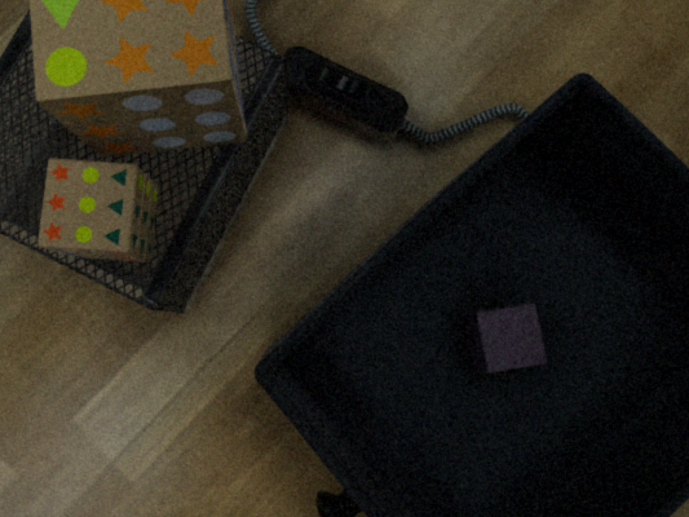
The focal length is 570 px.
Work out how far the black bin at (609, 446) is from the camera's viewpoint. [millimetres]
roughly 254 millimetres
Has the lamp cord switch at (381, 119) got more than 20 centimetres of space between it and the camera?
yes
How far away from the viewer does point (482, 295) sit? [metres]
roughly 0.267 metres
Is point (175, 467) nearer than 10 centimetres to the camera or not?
no
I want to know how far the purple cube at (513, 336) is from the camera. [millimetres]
roughly 241 millimetres
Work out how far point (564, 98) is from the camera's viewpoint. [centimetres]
roughly 21.4 centimetres
